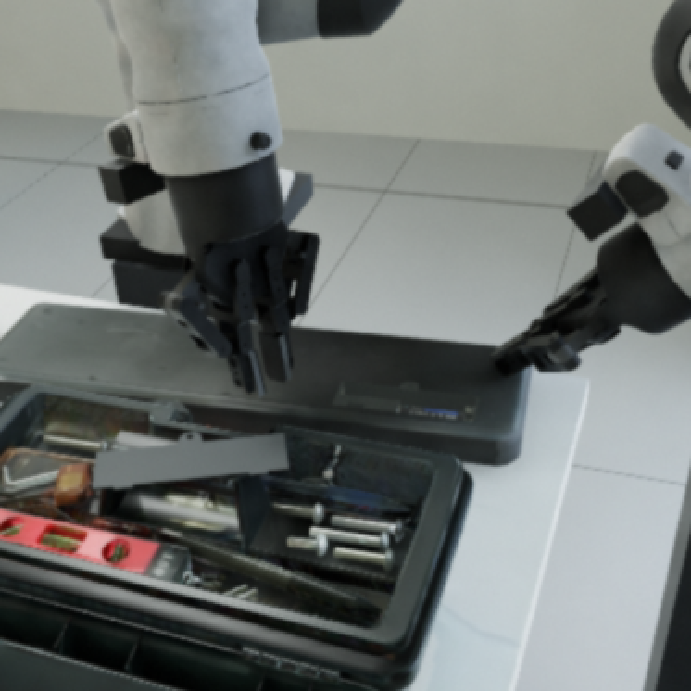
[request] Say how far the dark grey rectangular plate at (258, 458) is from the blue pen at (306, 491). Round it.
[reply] Just about 0.05m.
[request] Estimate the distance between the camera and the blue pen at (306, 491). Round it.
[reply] About 0.58m.
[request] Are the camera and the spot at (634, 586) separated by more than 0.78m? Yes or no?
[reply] yes
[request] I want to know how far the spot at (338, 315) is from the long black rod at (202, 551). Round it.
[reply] 1.94m
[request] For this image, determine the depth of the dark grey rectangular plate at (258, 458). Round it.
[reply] Close to 0.55m.
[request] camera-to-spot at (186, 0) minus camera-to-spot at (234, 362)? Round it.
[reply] Looks like -0.14m.
